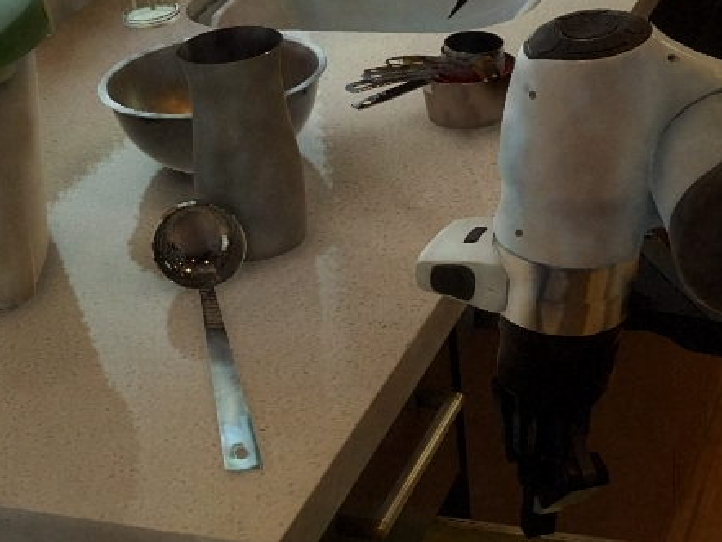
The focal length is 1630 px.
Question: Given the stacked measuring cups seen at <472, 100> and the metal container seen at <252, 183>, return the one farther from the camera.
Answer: the stacked measuring cups

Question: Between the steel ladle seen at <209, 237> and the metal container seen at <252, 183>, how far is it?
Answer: 0.2 feet

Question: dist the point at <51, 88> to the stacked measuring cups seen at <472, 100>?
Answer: 1.5 feet

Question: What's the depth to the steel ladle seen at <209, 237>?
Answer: 4.0 feet

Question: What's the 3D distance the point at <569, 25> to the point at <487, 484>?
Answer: 1.8 feet

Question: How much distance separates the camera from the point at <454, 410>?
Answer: 3.8 feet

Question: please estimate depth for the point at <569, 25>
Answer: 3.0 feet

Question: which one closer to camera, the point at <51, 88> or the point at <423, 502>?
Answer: the point at <423, 502>

